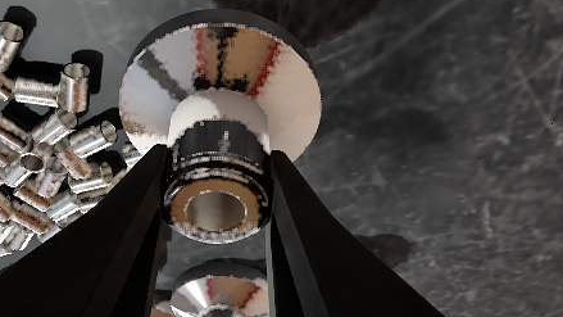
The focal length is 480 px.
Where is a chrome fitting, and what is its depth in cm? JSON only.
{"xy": [234, 122], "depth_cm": 11.1}
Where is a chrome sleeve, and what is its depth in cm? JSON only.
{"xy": [50, 126], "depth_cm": 18.8}
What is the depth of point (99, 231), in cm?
7.4
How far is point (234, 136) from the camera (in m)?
0.107
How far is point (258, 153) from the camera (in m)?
0.108
